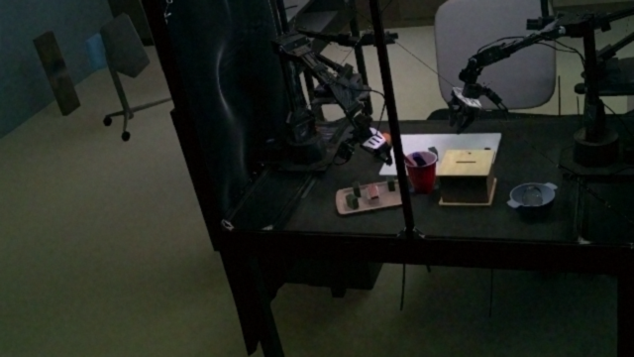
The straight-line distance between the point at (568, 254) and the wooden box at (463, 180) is 0.37 m.
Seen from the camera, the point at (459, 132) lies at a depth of 2.30 m.
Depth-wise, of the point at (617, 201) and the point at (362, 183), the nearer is the point at (617, 201).
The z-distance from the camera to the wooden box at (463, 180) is 2.11 m.
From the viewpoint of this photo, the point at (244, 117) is 2.54 m away.
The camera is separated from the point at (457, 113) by 2.27 m.
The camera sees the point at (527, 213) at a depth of 2.02 m.
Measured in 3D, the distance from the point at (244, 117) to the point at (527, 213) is 1.03 m.
